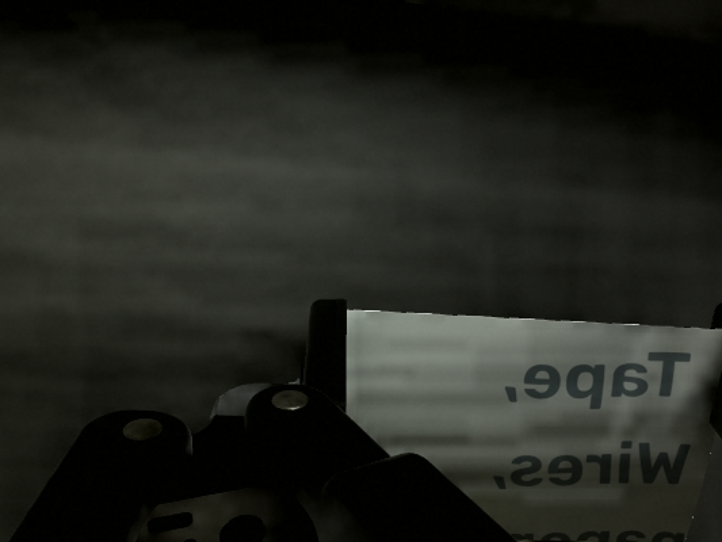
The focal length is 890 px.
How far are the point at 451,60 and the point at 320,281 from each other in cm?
6.1

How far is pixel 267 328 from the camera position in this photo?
20.3 cm

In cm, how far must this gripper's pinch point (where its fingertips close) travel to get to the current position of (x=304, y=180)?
6.3

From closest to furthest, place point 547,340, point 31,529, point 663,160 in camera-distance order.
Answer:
point 31,529 → point 547,340 → point 663,160

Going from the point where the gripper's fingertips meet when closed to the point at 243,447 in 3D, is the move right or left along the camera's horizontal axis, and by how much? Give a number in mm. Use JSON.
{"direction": "left", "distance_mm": 46}

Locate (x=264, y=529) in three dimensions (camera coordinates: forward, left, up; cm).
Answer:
(11.4, 1.2, -3.3)

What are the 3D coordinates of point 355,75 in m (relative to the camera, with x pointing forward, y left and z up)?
(0.204, 0.001, 0.045)

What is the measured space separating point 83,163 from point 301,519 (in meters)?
0.105

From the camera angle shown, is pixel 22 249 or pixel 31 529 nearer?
pixel 31 529

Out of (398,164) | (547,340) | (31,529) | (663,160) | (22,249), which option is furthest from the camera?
(663,160)

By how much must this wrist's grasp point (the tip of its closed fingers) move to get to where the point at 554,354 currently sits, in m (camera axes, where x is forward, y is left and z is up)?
(-0.013, -0.004, -0.003)

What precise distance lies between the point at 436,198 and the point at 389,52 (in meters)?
0.036

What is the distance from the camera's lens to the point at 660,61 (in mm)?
227

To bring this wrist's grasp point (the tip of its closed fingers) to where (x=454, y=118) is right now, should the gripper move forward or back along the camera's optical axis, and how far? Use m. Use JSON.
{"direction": "forward", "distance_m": 0.042}

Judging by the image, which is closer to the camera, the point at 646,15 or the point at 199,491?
the point at 199,491

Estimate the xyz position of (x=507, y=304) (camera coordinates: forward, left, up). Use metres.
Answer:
(0.220, -0.036, -0.008)

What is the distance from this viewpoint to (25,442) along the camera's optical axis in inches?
7.47

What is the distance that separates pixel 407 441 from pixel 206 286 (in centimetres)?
6.2

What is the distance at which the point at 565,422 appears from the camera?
16.3 centimetres

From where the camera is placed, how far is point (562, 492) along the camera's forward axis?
170 mm

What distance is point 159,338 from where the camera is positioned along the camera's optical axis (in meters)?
0.196

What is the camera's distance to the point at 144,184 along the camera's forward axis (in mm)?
193

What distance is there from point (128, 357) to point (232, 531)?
90 millimetres

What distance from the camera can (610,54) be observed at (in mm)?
223

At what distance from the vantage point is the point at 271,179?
0.201m

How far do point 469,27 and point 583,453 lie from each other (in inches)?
4.07

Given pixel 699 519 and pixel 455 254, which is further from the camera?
pixel 699 519
